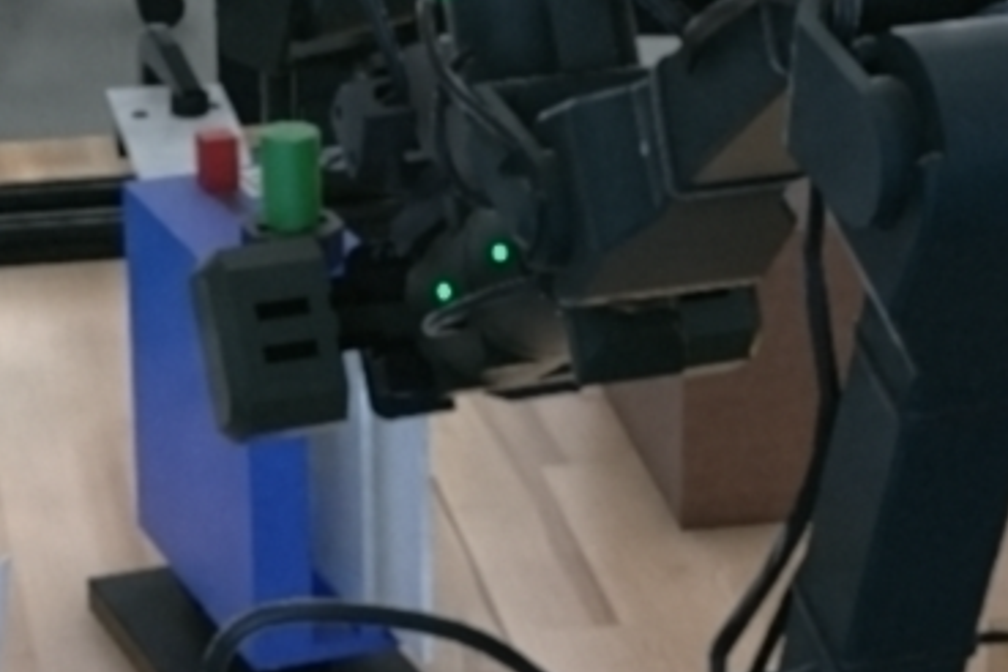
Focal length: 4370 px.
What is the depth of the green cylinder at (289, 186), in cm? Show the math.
True size ≈ 3.8 cm
Edge pixels: (288, 123), (291, 231)
Size in the image = √((291 − 288)² + (231 − 123)²) = 108 px
Depth = focal length × true size / size in the image = 4370 × 3.8 / 108 = 153.8 cm
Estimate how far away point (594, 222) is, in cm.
123.6
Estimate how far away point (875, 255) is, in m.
1.037
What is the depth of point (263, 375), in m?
1.391
